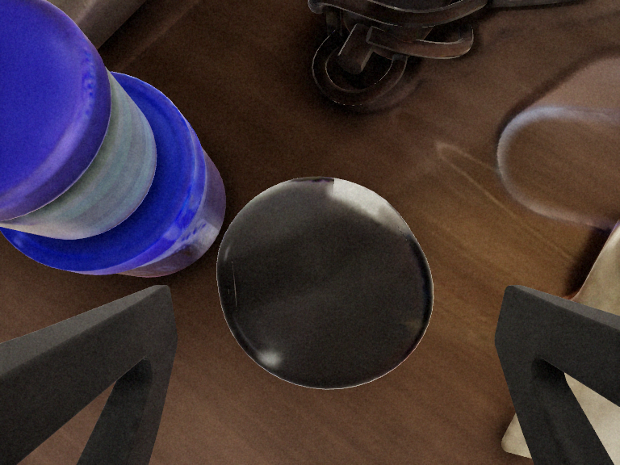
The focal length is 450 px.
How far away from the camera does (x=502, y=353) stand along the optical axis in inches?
3.48

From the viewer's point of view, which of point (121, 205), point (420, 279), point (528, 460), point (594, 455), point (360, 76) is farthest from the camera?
point (360, 76)

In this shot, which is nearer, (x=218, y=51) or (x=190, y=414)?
(x=190, y=414)

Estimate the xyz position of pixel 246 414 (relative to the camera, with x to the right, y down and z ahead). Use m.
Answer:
(-0.030, 0.085, 0.208)

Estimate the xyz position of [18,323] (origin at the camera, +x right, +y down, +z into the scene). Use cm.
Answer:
(-14.1, 4.4, 21.6)

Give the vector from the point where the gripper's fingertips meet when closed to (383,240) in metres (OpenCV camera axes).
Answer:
(0.010, -0.014, 0.001)

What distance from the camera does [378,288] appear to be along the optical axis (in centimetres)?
9.0

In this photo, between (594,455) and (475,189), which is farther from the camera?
(475,189)

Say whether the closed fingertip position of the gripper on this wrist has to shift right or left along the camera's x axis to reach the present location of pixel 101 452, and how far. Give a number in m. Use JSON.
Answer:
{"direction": "left", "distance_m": 0.038}

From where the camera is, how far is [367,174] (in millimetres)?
227

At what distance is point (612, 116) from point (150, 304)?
0.25m

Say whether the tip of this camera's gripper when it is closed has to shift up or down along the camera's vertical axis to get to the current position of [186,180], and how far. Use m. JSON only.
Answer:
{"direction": "up", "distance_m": 0.034}

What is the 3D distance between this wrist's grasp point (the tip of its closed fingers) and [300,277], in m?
0.01

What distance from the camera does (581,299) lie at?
7.83 inches

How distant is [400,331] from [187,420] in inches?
6.18

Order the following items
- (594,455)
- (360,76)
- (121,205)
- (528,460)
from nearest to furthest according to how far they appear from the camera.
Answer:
(594,455) < (121,205) < (528,460) < (360,76)

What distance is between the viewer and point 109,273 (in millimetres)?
164

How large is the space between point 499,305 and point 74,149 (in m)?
0.19

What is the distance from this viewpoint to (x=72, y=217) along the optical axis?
127 millimetres

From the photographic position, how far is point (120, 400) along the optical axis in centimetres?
7.4

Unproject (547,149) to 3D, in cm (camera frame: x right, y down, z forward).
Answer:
(12.1, -4.2, 22.8)

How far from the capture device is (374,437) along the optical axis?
20.6 centimetres

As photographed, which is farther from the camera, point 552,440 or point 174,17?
point 174,17

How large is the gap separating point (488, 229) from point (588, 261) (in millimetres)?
50

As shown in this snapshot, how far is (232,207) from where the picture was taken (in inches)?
8.85

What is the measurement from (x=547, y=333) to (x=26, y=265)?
0.23 meters

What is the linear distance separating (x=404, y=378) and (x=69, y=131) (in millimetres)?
173
